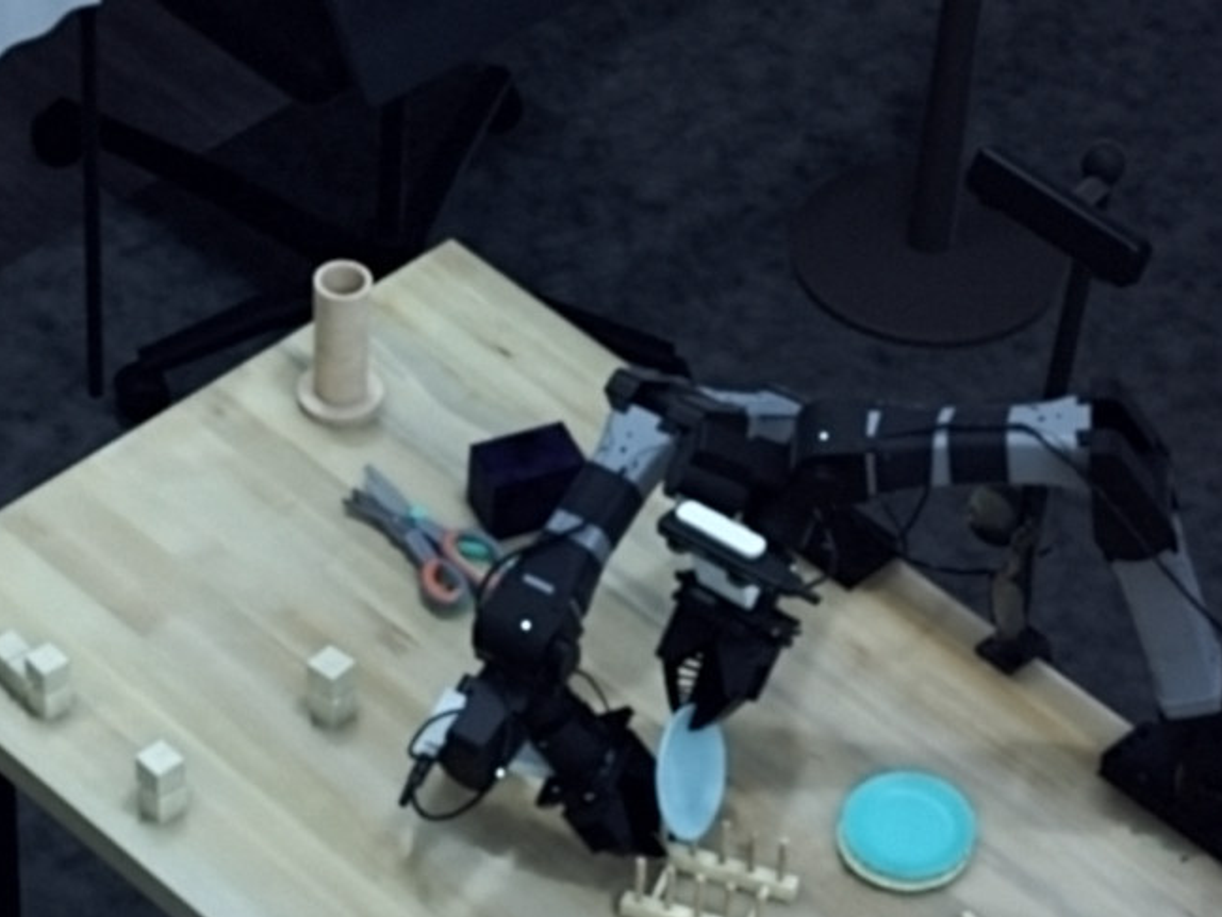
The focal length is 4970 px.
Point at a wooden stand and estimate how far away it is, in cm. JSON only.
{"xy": [338, 289], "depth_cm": 458.9}
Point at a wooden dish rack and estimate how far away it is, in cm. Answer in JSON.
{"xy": [638, 906], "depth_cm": 420.7}
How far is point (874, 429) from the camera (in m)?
4.020
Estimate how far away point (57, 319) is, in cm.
600.2
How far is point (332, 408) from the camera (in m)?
4.632
